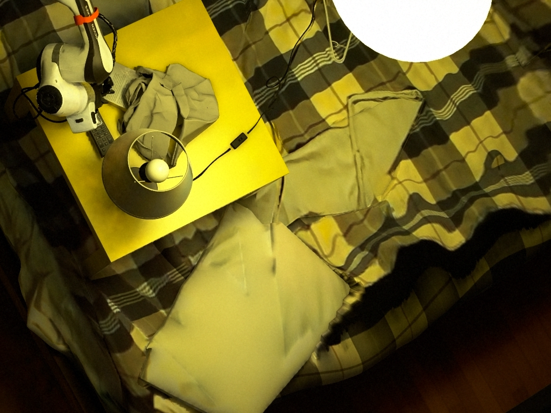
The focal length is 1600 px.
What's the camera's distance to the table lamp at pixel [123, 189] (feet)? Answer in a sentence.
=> Judging by eye, the table lamp at pixel [123, 189] is 12.7ft from the camera.
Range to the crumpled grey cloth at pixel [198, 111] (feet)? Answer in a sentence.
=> The distance from the camera to the crumpled grey cloth at pixel [198, 111] is 13.9ft.
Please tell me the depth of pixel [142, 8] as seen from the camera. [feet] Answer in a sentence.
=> From the lens, pixel [142, 8] is about 15.4ft away.
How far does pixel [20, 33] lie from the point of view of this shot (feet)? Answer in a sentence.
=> The range from the camera to pixel [20, 33] is 15.1ft.
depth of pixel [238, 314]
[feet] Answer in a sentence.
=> The camera is separated from pixel [238, 314] by 14.9ft.
